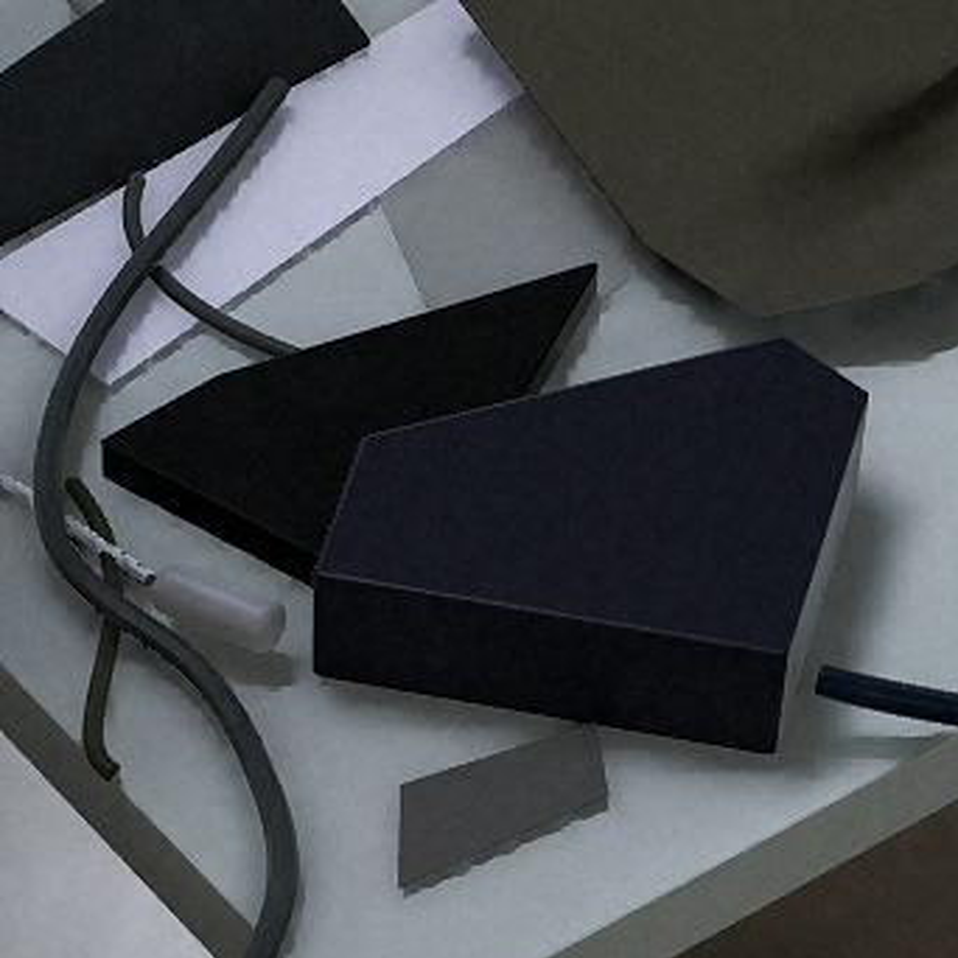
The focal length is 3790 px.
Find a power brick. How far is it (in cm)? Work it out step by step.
Location: (662, 603)
Opposite edges: (350, 471), (837, 556)
Size in the image = √((837 - 350)² + (556 - 471)²) = 494 px
Physical size ≈ 11.9 cm
Depth = focal length × physical size / size in the image = 3790 × 11.9 / 494 = 91.3 cm
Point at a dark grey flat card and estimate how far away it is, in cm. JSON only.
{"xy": [528, 774], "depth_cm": 87.9}
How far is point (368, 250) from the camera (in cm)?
103.2
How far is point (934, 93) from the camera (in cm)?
105.8
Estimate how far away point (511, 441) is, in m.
0.922
